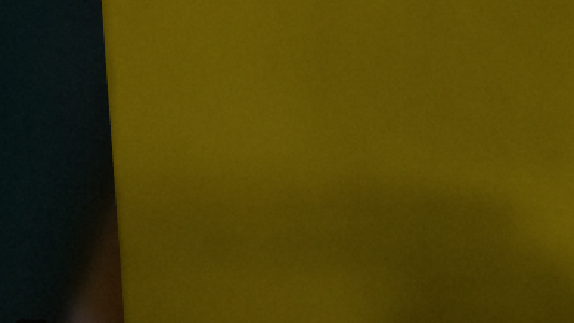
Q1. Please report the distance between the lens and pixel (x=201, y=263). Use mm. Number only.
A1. 118

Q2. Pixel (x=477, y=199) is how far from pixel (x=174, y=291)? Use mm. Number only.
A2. 45

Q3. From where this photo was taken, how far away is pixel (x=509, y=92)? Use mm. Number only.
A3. 110

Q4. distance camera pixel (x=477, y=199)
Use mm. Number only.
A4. 112

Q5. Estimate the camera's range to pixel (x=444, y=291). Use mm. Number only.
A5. 114

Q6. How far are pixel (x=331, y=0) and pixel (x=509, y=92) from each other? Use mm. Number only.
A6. 28

